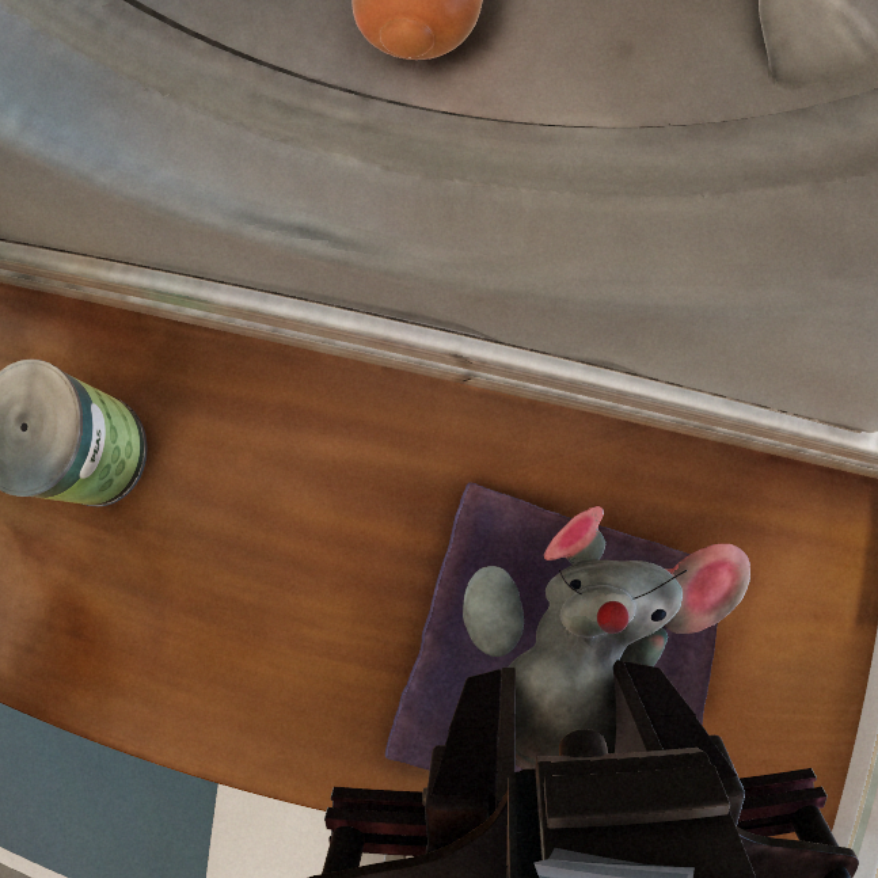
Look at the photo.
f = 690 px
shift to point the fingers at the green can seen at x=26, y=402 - Left by 164 mm, then up by 70 mm.
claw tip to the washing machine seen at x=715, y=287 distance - 108 mm.
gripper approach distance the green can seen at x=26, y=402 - 35 mm.
